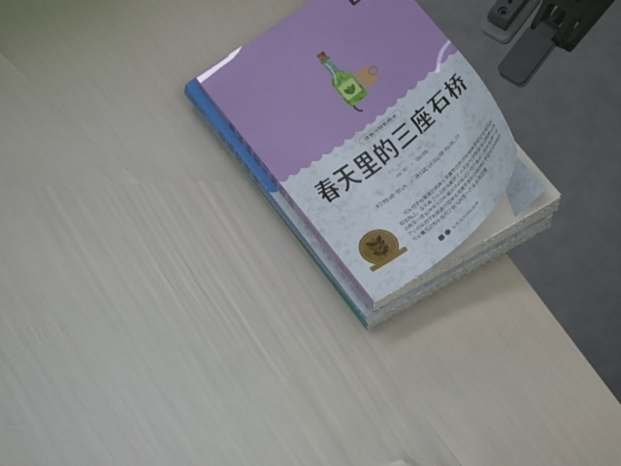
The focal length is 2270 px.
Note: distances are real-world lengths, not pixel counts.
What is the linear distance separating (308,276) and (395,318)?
2.49 inches

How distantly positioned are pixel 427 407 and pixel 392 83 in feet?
0.71

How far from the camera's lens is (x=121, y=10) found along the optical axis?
1.56 metres

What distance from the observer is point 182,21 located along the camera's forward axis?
1.56 metres

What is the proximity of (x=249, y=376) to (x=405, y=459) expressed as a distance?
0.11 metres

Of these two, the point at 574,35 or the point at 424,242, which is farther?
the point at 574,35

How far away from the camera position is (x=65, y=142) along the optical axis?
150.2 centimetres

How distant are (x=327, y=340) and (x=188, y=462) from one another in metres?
0.12

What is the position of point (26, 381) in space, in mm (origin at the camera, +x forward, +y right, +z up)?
(1405, -176, -92)

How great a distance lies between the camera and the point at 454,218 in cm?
141.9

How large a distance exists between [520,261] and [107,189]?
36.54 inches

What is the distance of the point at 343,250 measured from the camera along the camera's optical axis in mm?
1422

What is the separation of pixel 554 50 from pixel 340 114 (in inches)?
41.57

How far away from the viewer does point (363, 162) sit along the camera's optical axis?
1.45 meters

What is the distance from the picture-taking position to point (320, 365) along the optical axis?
4.648ft

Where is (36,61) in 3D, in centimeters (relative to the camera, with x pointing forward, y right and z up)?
(153.6, -18.6, 11.6)

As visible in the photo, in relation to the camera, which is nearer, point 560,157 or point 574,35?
point 574,35

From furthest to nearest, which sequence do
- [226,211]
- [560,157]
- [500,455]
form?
[560,157] → [226,211] → [500,455]

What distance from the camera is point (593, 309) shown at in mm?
2312

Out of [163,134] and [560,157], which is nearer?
[163,134]

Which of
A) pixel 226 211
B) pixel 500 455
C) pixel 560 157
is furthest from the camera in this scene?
pixel 560 157

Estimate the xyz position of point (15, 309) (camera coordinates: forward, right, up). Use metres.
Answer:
(1.432, -0.187, -0.048)

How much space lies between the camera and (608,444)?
1393 millimetres
